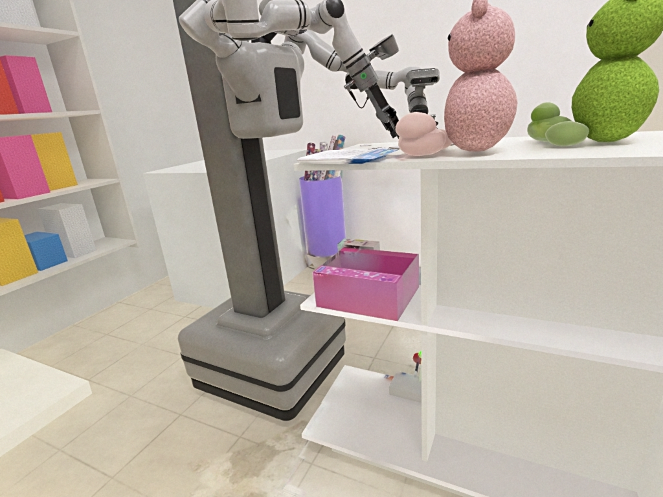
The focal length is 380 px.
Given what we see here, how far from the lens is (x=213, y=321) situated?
159.7 cm

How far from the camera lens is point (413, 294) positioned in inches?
45.41

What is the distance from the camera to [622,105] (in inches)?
28.29

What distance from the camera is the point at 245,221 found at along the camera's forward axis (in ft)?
4.522

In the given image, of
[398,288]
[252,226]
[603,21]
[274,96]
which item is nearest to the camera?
[603,21]

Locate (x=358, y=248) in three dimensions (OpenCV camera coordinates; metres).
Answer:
(0.088, 0.001, 1.257)

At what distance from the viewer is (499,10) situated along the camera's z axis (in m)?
0.703

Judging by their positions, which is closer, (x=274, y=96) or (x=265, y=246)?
(x=274, y=96)

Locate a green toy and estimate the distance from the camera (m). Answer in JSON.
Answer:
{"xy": [624, 28], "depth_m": 0.690}

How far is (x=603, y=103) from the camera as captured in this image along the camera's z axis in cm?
73.3

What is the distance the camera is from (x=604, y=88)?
0.727m

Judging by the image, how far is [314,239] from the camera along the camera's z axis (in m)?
2.654

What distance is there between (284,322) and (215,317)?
0.329 metres

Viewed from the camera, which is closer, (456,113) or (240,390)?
(456,113)

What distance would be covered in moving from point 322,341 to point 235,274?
0.435m

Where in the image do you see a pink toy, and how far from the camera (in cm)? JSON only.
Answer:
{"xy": [493, 32], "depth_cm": 69.3}

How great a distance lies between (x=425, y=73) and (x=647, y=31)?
555mm

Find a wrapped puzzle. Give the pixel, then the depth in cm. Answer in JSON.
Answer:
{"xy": [363, 154], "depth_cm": 85.3}

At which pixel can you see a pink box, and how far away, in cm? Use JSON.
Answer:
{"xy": [373, 292], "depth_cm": 103.3}

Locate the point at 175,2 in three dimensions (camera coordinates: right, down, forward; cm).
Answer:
(-48.7, -76.5, 119.3)

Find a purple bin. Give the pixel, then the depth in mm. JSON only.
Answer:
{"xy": [320, 218], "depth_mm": 2584}

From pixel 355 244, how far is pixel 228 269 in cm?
54.8
